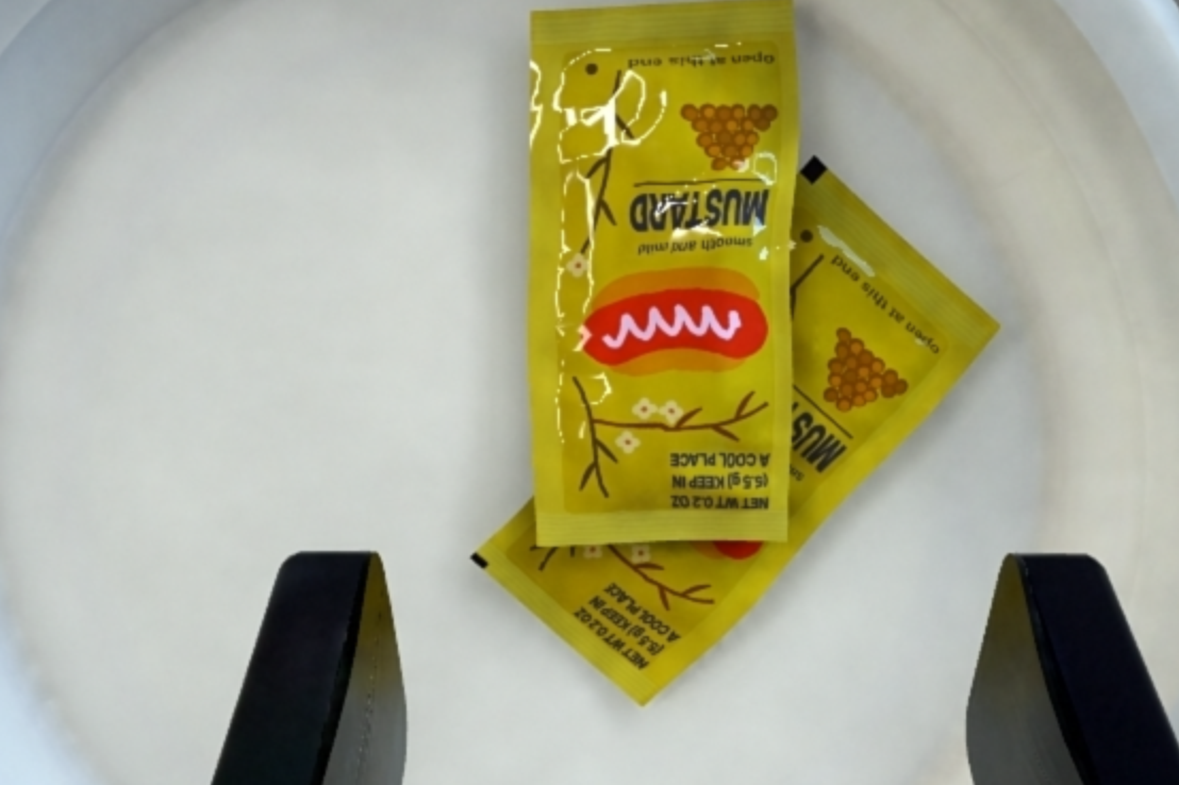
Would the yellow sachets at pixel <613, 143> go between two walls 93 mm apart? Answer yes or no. Yes
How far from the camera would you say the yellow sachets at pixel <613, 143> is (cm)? 19.3 cm
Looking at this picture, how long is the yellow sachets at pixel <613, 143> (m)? 0.077 m
